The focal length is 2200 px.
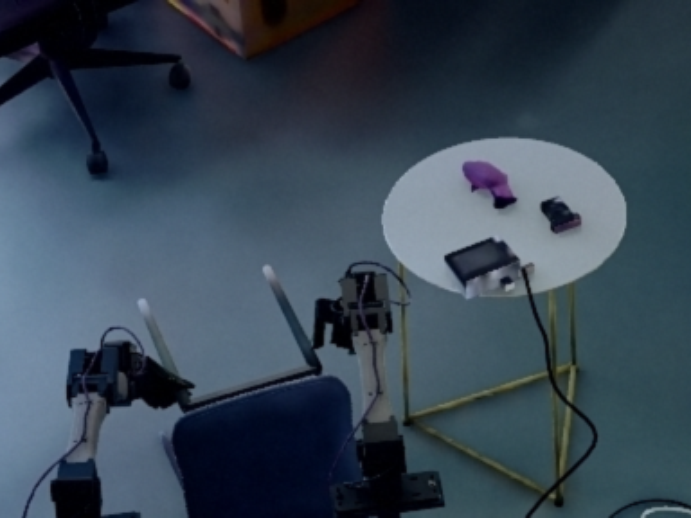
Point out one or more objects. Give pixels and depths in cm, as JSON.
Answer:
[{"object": "black gadget", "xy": [555, 213], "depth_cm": 455.2}]

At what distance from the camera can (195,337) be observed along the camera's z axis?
537.2 centimetres

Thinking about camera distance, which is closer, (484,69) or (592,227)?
(592,227)

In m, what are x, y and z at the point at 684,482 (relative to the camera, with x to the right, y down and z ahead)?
(0.758, 0.501, 4.909)

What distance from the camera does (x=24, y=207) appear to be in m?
5.779

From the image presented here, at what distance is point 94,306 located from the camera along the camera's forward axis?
548.0cm

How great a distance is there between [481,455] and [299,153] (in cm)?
121.2

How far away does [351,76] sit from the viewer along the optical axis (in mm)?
6083

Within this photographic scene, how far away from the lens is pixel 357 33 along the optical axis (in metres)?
6.227

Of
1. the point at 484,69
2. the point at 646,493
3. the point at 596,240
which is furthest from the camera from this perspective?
the point at 484,69

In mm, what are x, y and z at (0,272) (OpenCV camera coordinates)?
(-873, 34, 5600)

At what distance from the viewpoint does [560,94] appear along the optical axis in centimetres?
595.6

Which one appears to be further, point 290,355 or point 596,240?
point 290,355

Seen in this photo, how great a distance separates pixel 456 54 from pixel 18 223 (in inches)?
51.49

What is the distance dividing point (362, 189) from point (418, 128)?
0.281 meters

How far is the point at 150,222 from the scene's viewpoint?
18.695 ft

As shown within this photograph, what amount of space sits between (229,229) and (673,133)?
1.200 m

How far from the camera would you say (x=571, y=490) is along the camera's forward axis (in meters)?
4.919
